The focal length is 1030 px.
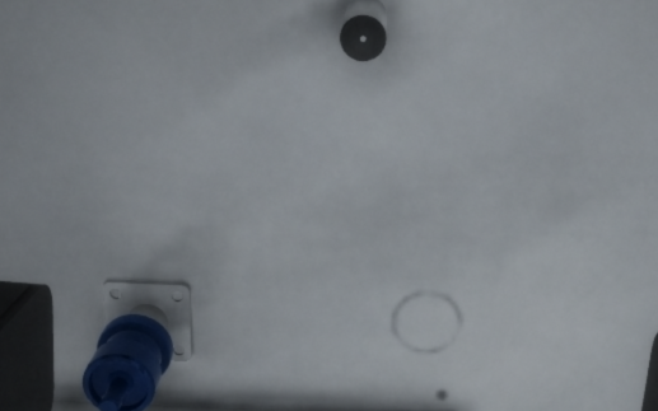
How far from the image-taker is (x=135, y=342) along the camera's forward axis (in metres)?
0.191

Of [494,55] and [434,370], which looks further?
[434,370]

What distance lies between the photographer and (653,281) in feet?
0.669

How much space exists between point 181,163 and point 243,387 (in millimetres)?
51

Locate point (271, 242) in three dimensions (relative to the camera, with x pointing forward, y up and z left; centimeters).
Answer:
(20.6, -0.7, 1.1)

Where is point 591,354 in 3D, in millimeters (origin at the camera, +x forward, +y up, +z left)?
(211, -31, -54)

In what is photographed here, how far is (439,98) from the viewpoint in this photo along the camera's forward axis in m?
0.193

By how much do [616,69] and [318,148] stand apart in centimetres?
5.8

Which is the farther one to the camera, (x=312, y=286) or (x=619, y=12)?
(x=312, y=286)

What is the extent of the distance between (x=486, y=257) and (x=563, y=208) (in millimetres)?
18

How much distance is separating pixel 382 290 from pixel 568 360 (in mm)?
42

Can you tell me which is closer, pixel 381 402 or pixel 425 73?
pixel 425 73

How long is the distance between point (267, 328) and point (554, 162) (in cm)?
6.7

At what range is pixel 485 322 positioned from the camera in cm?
20.9

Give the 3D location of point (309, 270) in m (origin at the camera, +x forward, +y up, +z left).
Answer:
(0.207, -0.013, 0.004)

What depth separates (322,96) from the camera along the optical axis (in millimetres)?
194

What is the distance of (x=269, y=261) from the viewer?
0.207 meters

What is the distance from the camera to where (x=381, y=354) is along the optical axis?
0.700ft

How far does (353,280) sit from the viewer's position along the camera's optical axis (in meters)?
0.208

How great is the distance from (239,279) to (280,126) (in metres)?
0.034

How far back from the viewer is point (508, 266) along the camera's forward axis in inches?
8.05
